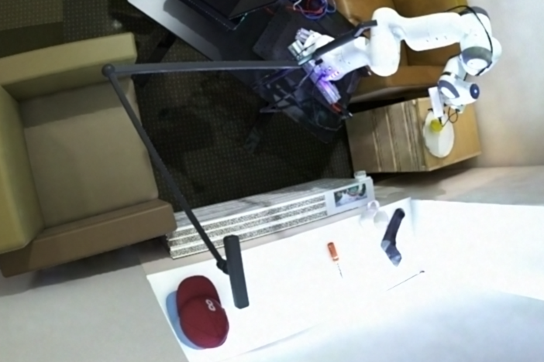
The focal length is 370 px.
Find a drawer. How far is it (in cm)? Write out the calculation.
Pixel: (389, 138)
Endpoints: (382, 106), (392, 171)
Size in pixels = sqrt((392 - 382)^2 + (171 - 106)^2) = 66 px
Physical size: about 38.4 cm
Distance from the camera = focal length * physical size / size in pixels = 370 * 38.4 / 66 = 215.3 cm
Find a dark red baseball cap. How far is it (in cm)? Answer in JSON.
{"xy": [209, 326], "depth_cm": 108.8}
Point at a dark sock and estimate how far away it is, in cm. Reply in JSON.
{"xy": [388, 240], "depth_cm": 161.9}
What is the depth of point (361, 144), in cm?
231.7
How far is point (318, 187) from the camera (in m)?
1.875
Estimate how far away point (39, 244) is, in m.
1.064
